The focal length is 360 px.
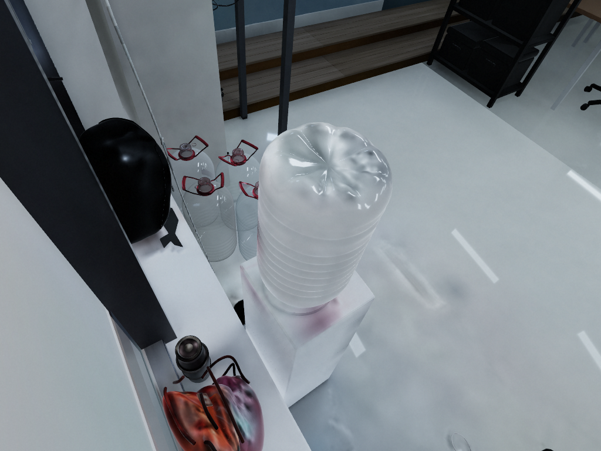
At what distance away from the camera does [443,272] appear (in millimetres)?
2114

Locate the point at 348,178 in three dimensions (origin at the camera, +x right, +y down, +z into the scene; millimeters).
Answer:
(84, -82, 633)

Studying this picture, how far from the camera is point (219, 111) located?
1.911 metres

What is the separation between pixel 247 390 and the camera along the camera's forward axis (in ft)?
3.762

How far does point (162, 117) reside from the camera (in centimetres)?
175.9

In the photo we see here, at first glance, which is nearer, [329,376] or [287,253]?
[287,253]

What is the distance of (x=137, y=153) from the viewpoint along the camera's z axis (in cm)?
135.1

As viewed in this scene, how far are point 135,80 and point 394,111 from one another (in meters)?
2.154

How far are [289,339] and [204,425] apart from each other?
285mm

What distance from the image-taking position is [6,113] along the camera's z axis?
0.522 metres

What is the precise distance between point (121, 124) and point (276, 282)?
40.05 inches

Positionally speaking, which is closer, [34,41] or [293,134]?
[293,134]

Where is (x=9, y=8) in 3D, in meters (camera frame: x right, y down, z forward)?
(-0.363, -0.270, 0.449)

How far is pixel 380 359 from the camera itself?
69.83 inches

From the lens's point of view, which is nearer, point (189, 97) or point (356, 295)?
point (356, 295)

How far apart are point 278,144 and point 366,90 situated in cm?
283.7

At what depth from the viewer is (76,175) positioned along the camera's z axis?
651 mm

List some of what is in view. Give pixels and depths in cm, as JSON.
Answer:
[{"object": "pouch", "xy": [185, 410], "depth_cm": 90.4}, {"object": "white cord", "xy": [117, 27], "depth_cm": 127.5}, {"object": "upturned water jug", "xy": [334, 188], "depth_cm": 60.4}]
